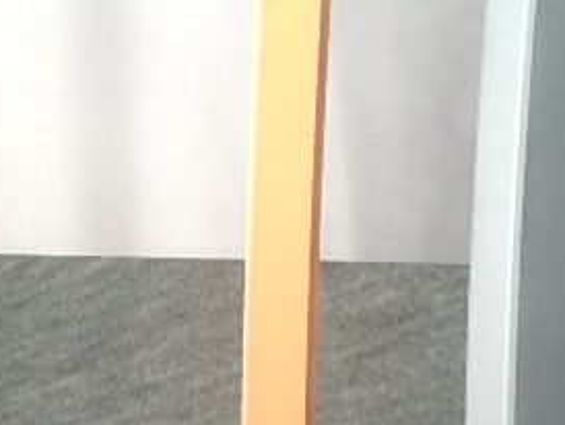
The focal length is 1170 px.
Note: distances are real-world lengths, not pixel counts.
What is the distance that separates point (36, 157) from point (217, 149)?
0.050 metres

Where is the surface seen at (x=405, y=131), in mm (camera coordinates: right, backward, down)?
(32, -311, -21)

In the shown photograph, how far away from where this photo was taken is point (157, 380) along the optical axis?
1575 mm

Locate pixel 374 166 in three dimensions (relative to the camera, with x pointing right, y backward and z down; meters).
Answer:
(0.023, -0.295, -0.012)

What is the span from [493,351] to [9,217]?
0.090 meters

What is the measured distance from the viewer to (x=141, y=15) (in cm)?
24.4

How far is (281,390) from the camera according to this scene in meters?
0.111

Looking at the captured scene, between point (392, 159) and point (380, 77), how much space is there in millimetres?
23

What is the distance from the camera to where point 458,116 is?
336 millimetres

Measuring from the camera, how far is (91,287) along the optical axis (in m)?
1.668

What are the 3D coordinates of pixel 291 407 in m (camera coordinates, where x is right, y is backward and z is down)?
(0.001, -0.111, 0.019)

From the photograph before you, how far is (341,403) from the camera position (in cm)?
137.6

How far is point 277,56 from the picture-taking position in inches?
4.35

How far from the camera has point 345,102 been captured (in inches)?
11.54

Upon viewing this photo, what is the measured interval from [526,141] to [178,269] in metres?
1.361

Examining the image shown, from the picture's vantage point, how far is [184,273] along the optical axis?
1550 mm

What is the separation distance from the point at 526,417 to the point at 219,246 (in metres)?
0.071
